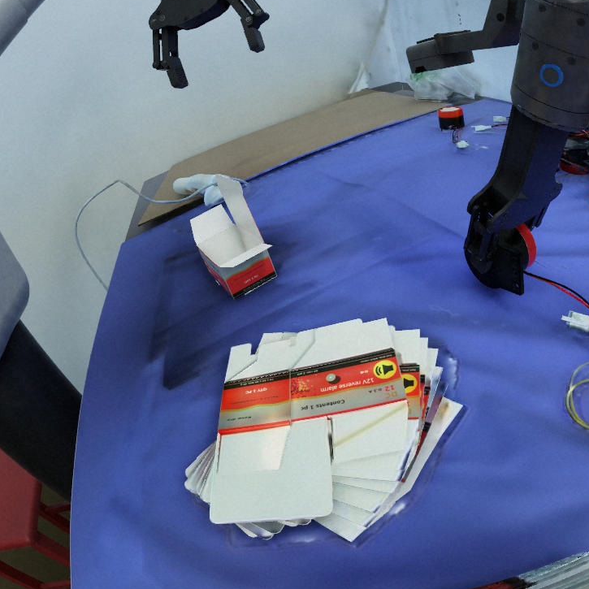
farther of pixel x=239, y=522 and the flat box at x=364, y=397 ... the flat box at x=364, y=397
sensor-to-pixel x=432, y=186 distance ... 513 millimetres
front-most of pixel x=467, y=84, pixel x=479, y=348 ... pixel x=479, y=348
distance between pixel x=482, y=170 and the flat box at x=364, y=397 ... 430 millimetres
